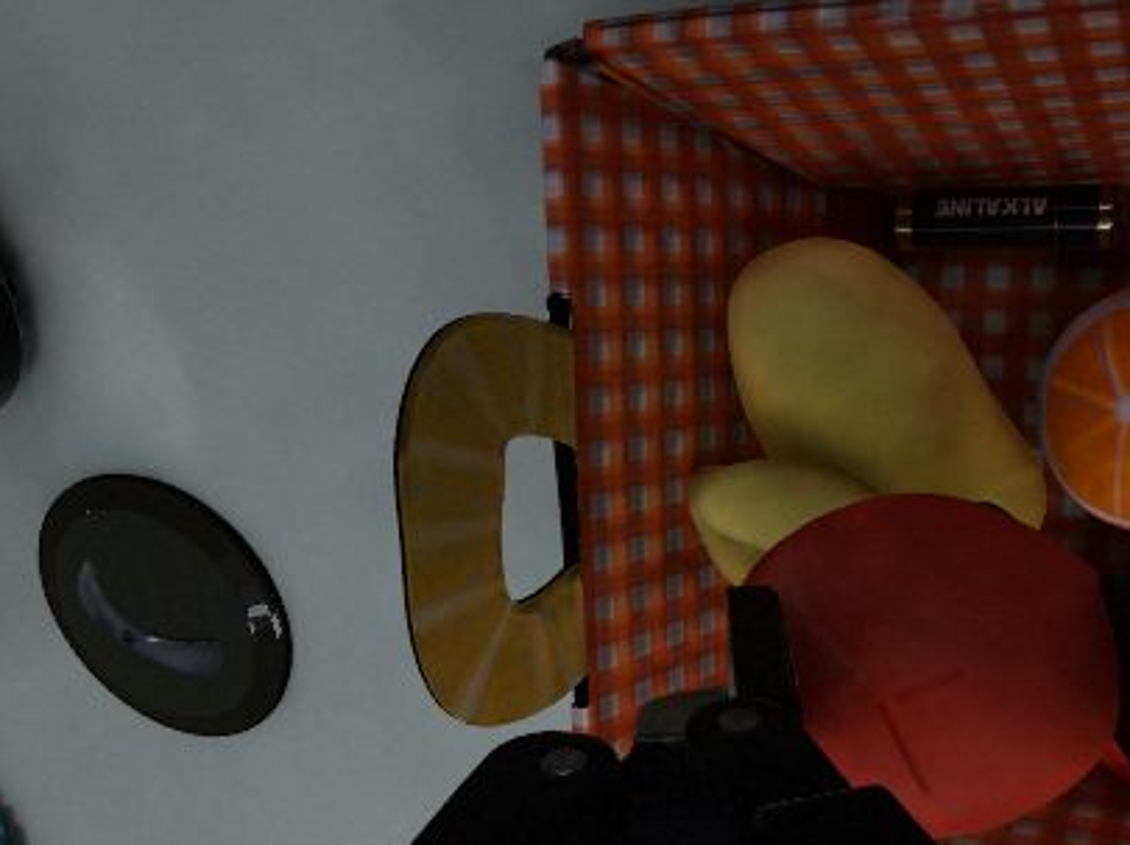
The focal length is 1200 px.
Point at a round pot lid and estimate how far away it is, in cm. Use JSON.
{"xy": [160, 598], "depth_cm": 43.4}
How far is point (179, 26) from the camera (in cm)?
34.8
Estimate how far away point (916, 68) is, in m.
0.211
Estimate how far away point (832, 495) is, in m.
0.231
